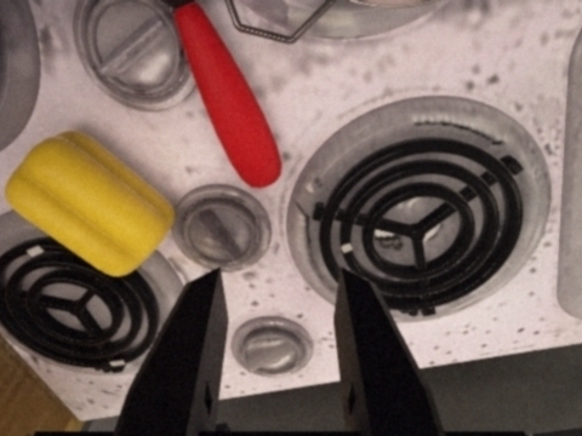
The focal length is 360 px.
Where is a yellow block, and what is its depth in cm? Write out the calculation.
Pixel: (89, 202)
Edges: (60, 242), (122, 162)
Span in the image = sqrt((122 - 60)^2 + (242 - 162)^2) = 101 px
Real span ≈ 4.5 cm
Distance from the camera = focal length * real span / span in the image = 360 * 4.5 / 101 = 16.0 cm
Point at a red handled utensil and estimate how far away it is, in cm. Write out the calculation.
Pixel: (258, 167)
Edges: (201, 100), (244, 78)
Span in the image = sqrt((244 - 201)^2 + (100 - 78)^2) = 48 px
Real span ≈ 2.1 cm
Distance from the camera = focal length * real span / span in the image = 360 * 2.1 / 48 = 15.8 cm
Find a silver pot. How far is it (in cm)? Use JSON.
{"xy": [268, 34], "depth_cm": 12.5}
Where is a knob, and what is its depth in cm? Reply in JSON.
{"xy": [214, 231], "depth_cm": 18.6}
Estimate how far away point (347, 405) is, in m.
0.089
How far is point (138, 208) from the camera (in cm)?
16.2
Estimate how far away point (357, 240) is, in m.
0.199
